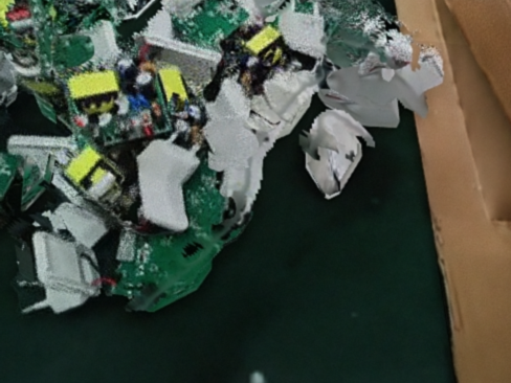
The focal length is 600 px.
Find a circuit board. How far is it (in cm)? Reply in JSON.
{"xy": [115, 188], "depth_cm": 31.3}
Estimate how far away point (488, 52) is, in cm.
47.3
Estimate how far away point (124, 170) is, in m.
0.34
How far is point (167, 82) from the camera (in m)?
0.36
